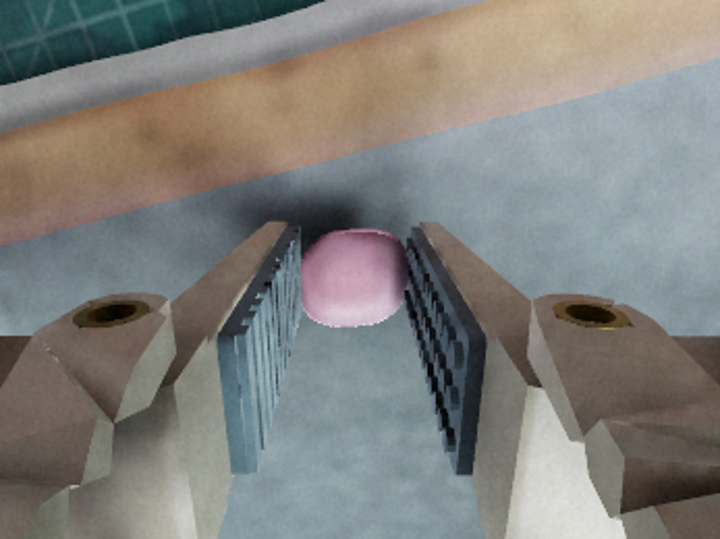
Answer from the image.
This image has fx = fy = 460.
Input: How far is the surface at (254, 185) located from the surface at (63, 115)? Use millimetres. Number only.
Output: 45
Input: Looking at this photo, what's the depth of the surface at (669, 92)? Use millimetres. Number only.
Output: 113
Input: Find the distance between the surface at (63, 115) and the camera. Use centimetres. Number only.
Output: 10.6
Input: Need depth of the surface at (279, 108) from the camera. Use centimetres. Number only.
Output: 10.9
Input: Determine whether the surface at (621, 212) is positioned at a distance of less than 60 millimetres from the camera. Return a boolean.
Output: false
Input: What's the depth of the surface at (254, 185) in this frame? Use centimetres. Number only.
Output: 11.5
